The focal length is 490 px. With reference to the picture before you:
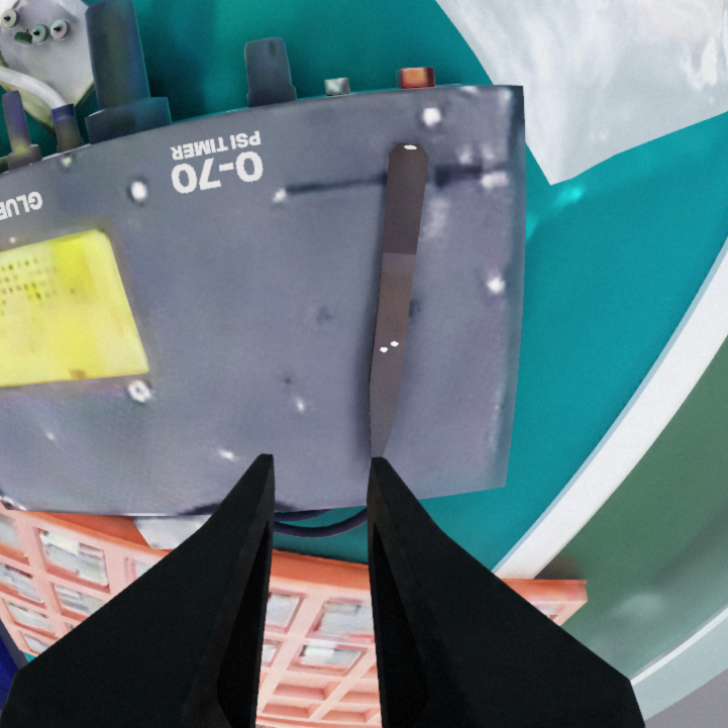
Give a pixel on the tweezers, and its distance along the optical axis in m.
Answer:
(398, 240), 0.129 m

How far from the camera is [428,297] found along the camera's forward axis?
0.142m

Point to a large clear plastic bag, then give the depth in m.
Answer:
[587, 34], 0.119 m

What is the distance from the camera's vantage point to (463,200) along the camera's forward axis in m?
0.126

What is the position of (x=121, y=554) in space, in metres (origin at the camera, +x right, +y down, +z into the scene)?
(-0.153, 0.124, 0.270)

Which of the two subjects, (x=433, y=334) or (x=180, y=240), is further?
(x=433, y=334)

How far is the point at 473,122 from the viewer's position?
0.377 ft

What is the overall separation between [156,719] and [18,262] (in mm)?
144

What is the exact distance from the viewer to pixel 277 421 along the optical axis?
164mm

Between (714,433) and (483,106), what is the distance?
0.289 metres

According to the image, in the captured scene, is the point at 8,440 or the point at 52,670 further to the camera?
the point at 8,440

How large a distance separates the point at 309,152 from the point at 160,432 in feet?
0.361

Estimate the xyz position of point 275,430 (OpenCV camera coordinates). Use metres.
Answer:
(-0.031, 0.023, 0.166)

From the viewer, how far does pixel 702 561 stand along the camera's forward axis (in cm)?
37.4

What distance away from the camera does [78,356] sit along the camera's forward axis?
146mm

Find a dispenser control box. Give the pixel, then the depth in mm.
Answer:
(112, 320), 140 mm

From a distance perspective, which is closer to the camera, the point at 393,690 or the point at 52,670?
the point at 52,670

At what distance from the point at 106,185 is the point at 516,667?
141 mm

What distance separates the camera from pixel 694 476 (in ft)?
0.971

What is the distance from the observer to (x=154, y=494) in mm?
182
